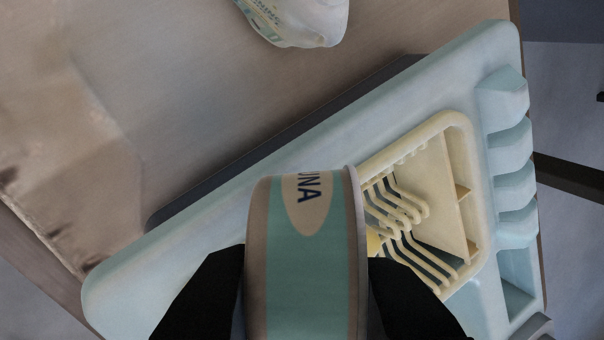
Q: delta depth the yellow dish rack at pixel (428,185) vs the tuna can at pixel (307,301) in centimeters? Answer in JSON.
A: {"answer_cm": 14}
Q: delta depth the surface at (381,217) vs the surface at (279,221) in centimeters? Answer in JSON.
A: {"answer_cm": 13}
Q: delta depth the surface at (248,167) vs the surface at (112,295) in centimeters? Answer in JSON.
A: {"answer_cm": 7}
Q: delta depth the surface at (437,259) vs the surface at (325,195) in centimeters? Answer in JSON.
A: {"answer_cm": 16}
Q: Let me check the distance from the yellow dish rack at pixel (428,185) to the tuna can at pixel (307,301). [centimeters] Answer in JSON.
A: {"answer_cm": 16}
Q: please estimate depth for the surface at (335,215)
[centimeters] Answer in JSON.
A: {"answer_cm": 10}
